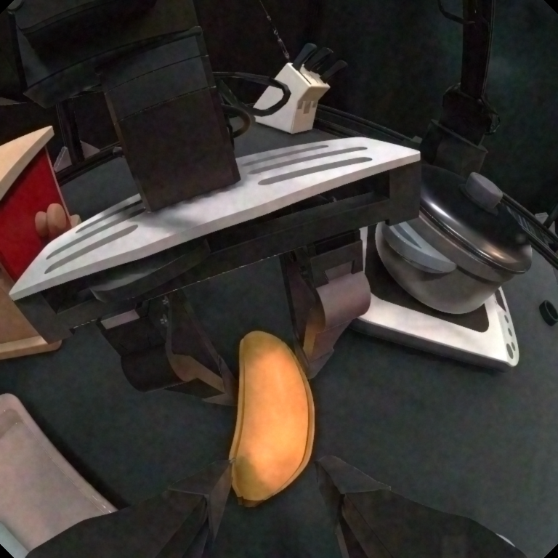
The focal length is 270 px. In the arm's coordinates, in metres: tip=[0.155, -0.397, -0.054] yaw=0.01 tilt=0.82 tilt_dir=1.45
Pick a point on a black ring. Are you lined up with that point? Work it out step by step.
Black ring: pixel (545, 313)
Going straight down, the gripper lands at: (271, 464)
Offset right in the picture ≈ 0.356 m
Offset up in the picture ≈ 0.105 m
Picture right, in the arm's axes = (cos(yaw), sin(yaw)) = (cos(0.01), sin(0.01)) = (1.000, 0.010)
Picture up, in the arm's axes = (-sin(yaw), cos(yaw)) = (-0.010, 1.000)
Move = offset right × picture right + offset up × picture up = 0.356 × (1.000, 0.010) + 0.105 × (-0.010, 1.000) = (0.355, 0.109) m
New position = tip + move = (0.155, -0.397) + (0.355, 0.109) = (0.510, -0.288) m
Length of the move = √(0.355² + 0.109²) = 0.371 m
Lined up (within 0.02 m)? 0.371 ≥ 0.02, so no
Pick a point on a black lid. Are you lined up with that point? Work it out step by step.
Black lid: pixel (489, 223)
Going straight down, the gripper lands at: (271, 464)
Offset right in the picture ≈ 0.120 m
Offset up in the picture ≈ 0.102 m
Picture right, in the arm's axes = (cos(yaw), sin(yaw)) = (cos(0.01), sin(0.01)) = (1.000, 0.010)
Picture up, in the arm's axes = (-sin(yaw), cos(yaw)) = (-0.010, 1.000)
Move = offset right × picture right + offset up × picture up = 0.120 × (1.000, 0.010) + 0.102 × (-0.010, 1.000) = (0.119, 0.103) m
New position = tip + move = (0.155, -0.397) + (0.119, 0.103) = (0.274, -0.294) m
Length of the move = √(0.119² + 0.103²) = 0.157 m
Lined up (within 0.02 m)? 0.157 ≥ 0.02, so no
